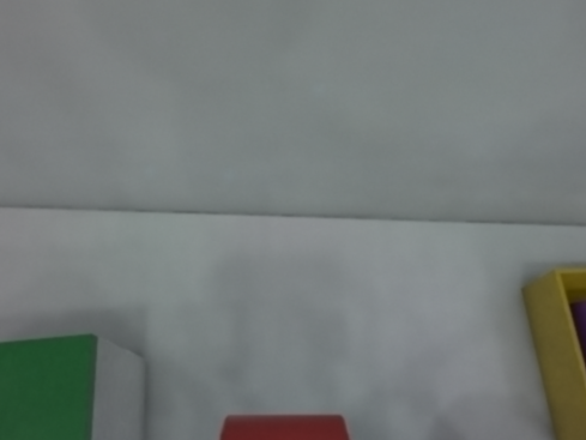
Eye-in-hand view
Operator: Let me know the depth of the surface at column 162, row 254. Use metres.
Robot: 0.410 m.
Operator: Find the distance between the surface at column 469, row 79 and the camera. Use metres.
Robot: 0.270 m.
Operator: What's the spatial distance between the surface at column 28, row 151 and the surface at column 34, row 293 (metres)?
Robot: 0.128 m.
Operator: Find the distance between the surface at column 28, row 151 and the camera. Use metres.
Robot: 0.352 m.
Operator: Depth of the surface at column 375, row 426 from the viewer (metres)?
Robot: 0.353 m.
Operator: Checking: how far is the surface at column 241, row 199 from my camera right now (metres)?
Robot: 0.417 m.
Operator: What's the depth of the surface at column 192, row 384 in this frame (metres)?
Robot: 0.363 m.
